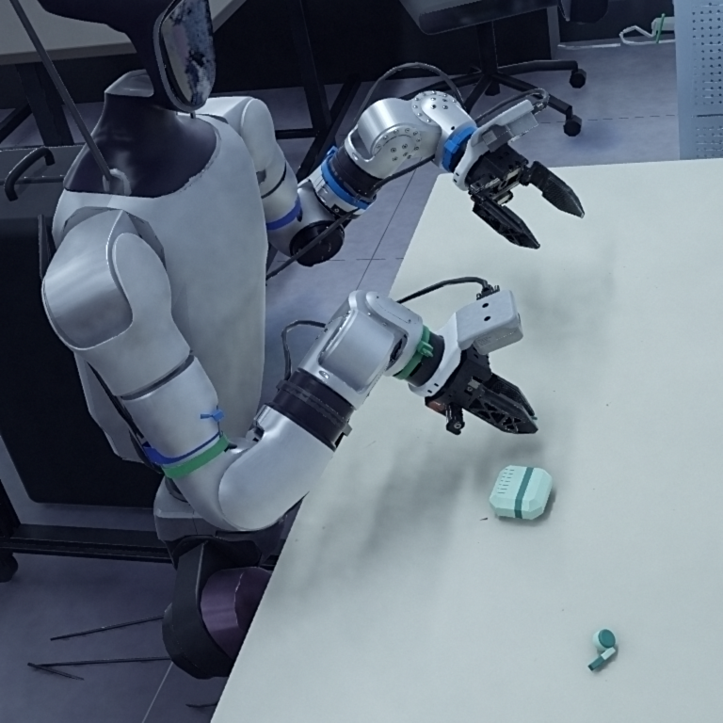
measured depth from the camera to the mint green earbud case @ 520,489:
963 millimeters
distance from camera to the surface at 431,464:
1044 millimeters
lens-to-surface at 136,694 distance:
1893 millimeters
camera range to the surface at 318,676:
863 millimeters
